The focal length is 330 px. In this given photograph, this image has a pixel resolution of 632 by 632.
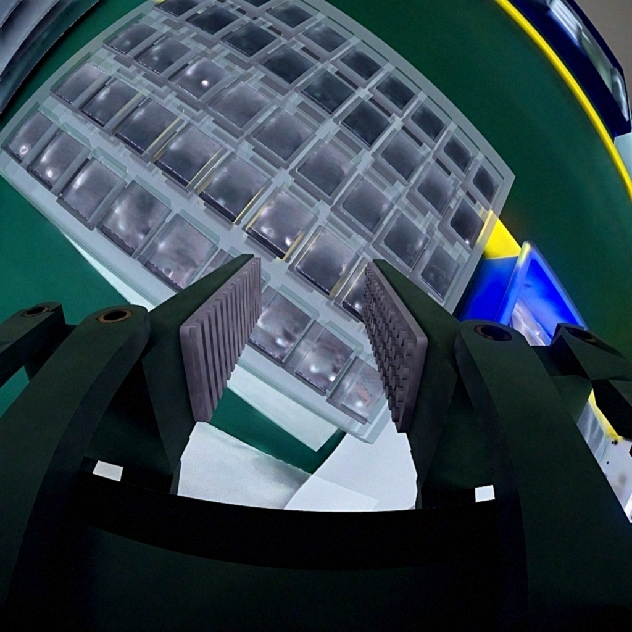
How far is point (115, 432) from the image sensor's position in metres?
0.04

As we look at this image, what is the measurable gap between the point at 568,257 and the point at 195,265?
0.38m

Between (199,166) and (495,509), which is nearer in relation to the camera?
(495,509)

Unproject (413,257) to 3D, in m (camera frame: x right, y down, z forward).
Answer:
(0.054, -0.032, 0.172)

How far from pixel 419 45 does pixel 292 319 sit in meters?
0.29

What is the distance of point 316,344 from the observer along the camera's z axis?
156 mm

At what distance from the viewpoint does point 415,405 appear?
5.9 centimetres

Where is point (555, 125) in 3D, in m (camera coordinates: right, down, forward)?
(0.316, -0.251, 0.295)

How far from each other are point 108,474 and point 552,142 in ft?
1.77

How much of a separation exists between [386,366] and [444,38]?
1.188 feet

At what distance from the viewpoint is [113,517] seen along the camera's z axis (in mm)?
19

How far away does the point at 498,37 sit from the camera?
0.870 feet

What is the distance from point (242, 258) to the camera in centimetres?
10.8

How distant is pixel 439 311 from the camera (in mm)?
65

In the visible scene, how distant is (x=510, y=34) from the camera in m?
0.28

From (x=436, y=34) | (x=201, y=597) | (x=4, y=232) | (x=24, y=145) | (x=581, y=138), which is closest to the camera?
(x=201, y=597)

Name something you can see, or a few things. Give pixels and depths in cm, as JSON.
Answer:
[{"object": "small square plate", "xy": [169, 260], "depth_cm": 13.3}]

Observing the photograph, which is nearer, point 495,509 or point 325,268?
point 495,509
